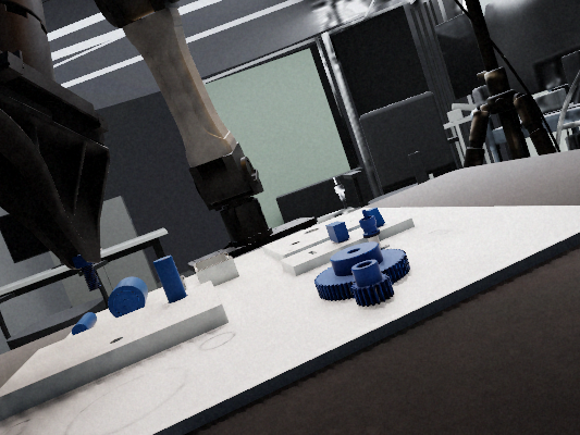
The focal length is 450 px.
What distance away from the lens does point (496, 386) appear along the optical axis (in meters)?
0.15

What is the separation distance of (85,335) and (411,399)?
0.29m

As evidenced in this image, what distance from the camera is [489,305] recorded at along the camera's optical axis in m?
0.21

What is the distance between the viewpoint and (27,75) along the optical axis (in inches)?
9.86

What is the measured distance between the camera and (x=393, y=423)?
14.9cm

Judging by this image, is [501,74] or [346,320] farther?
[501,74]

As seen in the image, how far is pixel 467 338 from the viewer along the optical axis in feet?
0.61

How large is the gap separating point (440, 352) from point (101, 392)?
19.3 centimetres

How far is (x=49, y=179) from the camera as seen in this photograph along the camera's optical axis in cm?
26.6

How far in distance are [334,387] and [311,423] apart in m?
0.02

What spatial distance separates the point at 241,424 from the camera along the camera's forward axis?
182 mm

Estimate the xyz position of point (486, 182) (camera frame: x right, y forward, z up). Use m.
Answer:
(0.230, 0.518, 0.041)

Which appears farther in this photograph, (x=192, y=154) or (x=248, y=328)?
(x=192, y=154)

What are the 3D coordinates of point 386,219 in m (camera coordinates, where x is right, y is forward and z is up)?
(0.093, 0.428, -0.002)

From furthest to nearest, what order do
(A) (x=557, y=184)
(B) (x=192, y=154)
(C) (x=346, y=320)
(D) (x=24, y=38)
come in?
1. (B) (x=192, y=154)
2. (A) (x=557, y=184)
3. (D) (x=24, y=38)
4. (C) (x=346, y=320)

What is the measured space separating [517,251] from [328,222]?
0.31 meters

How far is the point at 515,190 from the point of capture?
0.42 m

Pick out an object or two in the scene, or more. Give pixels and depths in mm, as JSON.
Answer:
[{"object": "blue rectangular block", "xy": [335, 234], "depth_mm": 390}, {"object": "light stand", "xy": [521, 106], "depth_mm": 709}, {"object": "small blue gear", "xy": [370, 290], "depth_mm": 241}]
